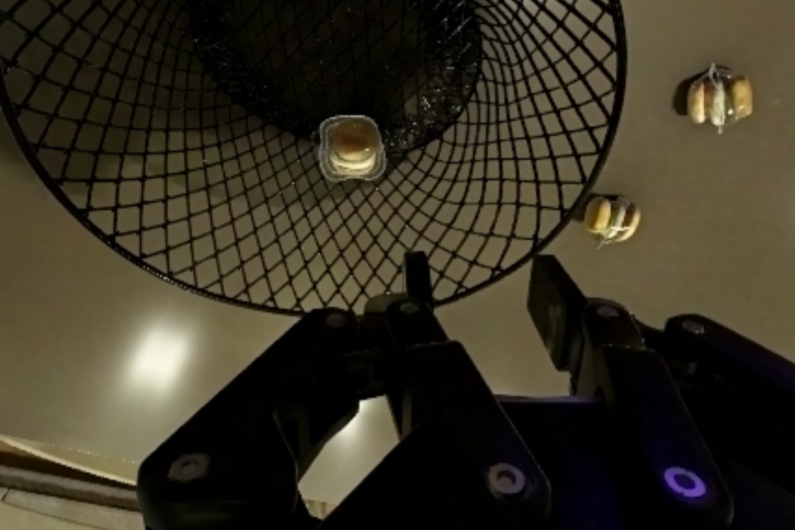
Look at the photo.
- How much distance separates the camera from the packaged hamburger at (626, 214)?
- The camera is 299 millimetres from the packaged hamburger at (626, 214).
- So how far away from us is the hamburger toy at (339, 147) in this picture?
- The depth is 250 millimetres.
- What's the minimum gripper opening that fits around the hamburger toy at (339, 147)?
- 34 millimetres or so.
